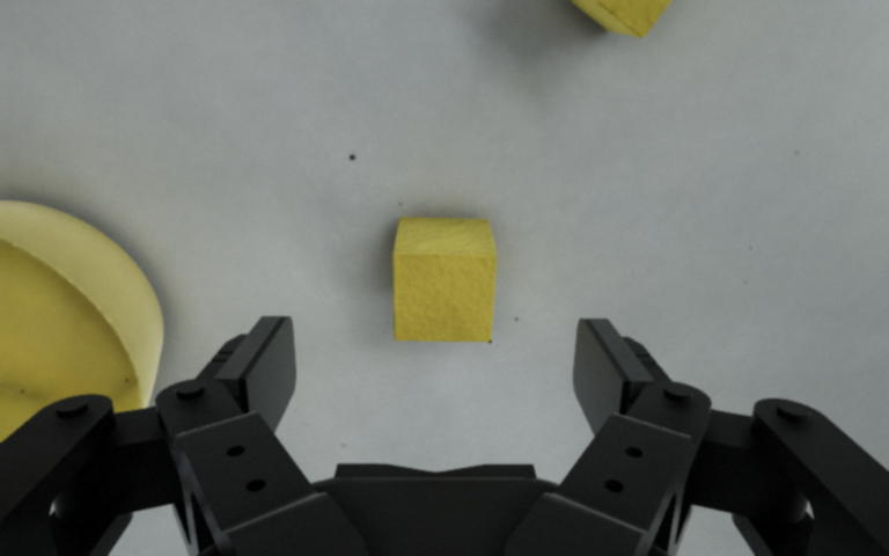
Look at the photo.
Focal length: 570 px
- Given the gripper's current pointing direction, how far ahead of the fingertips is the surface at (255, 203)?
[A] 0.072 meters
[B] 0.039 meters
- [A]
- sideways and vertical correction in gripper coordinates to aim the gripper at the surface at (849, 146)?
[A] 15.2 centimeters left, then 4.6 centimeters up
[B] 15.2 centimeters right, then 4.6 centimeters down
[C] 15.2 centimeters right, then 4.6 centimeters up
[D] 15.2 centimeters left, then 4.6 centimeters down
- [C]
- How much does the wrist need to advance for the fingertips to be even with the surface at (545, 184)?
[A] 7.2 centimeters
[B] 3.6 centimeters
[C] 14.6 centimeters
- [A]
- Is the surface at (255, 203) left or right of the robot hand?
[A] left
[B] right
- [A]
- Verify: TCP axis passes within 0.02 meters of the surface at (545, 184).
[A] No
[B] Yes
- [A]
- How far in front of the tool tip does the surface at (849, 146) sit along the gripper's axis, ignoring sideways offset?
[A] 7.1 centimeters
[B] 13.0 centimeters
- [A]
